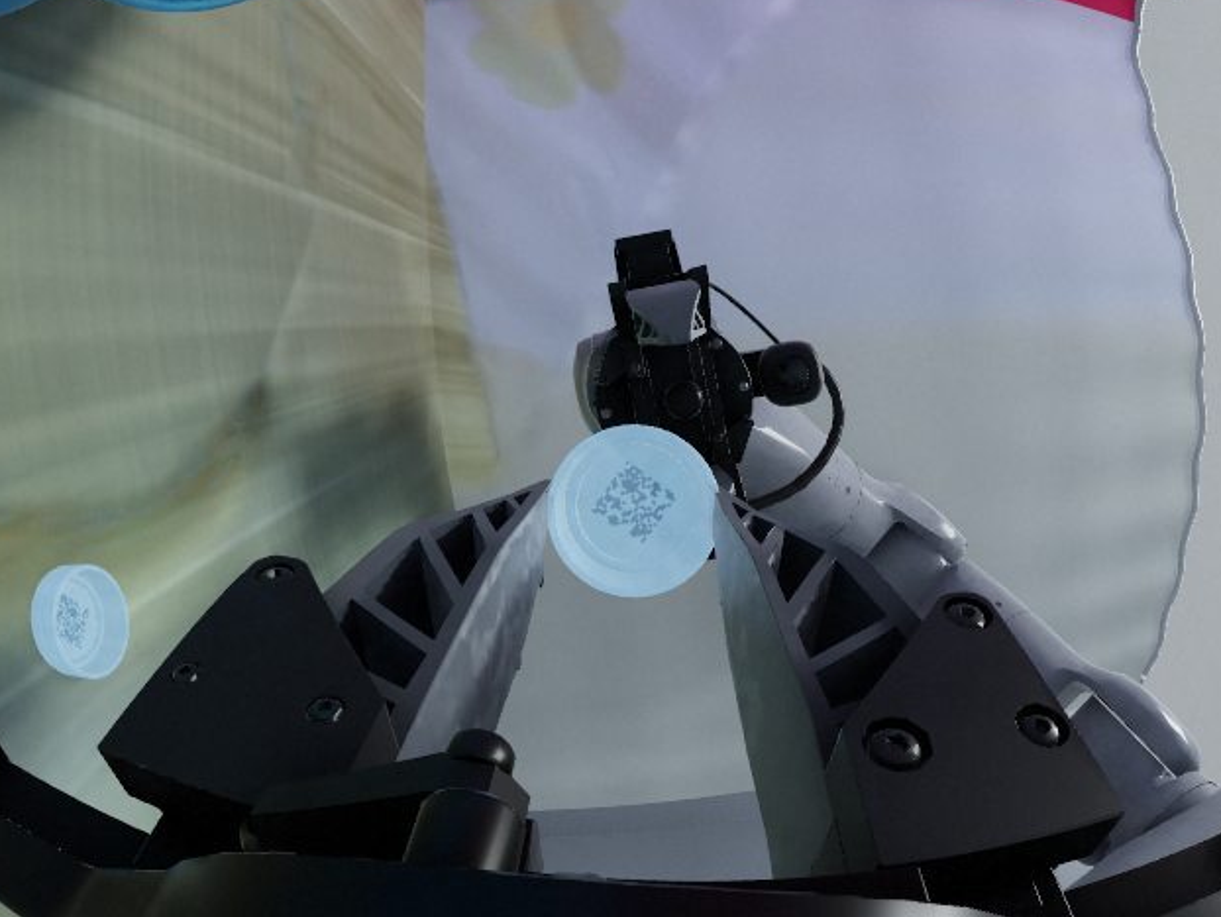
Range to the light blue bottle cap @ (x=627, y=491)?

About 12.8 cm

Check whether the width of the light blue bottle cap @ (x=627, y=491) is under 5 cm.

Yes

